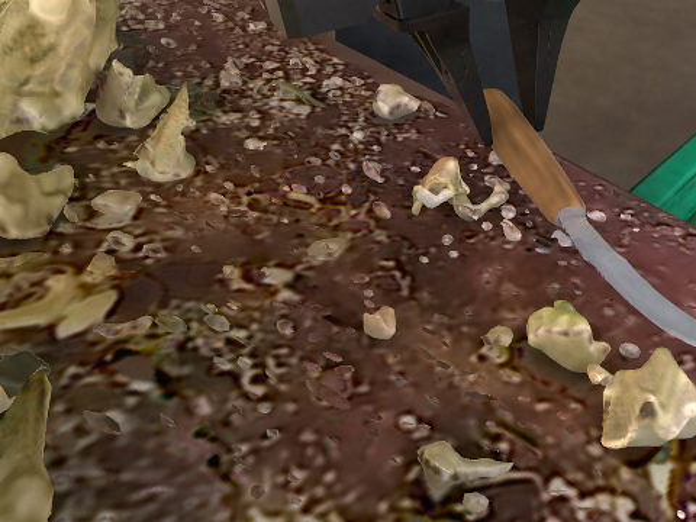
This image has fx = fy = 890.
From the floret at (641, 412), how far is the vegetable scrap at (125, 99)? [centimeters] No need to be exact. 30 cm
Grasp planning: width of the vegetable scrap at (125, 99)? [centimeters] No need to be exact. 3 cm
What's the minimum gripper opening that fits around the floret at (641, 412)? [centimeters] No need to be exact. 4 cm
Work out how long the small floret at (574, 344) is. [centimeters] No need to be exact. 3 cm
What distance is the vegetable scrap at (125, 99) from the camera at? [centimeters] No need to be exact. 45 cm
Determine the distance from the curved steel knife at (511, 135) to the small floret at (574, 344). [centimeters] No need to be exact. 12 cm
